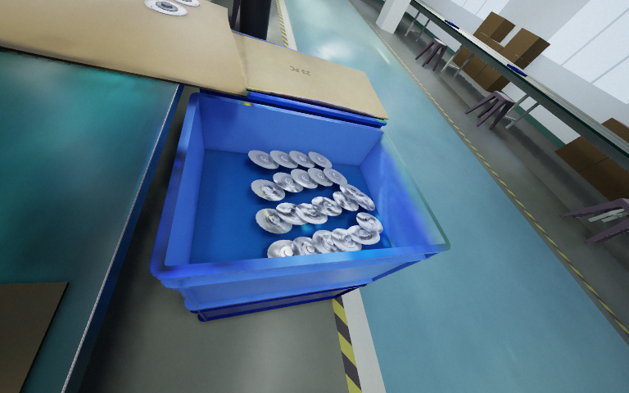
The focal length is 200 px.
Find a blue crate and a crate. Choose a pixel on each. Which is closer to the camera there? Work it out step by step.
Blue crate: pixel (223, 277), depth ≈ 34.9 cm
Crate: pixel (320, 298), depth ≈ 94.2 cm
Depths: 34.9 < 94.2
Closer: blue crate
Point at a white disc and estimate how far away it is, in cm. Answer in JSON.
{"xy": [167, 5], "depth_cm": 54.0}
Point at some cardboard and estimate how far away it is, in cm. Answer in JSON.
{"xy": [341, 85], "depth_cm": 77.9}
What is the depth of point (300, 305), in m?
0.906
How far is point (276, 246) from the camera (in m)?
0.481
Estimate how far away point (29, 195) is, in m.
0.223
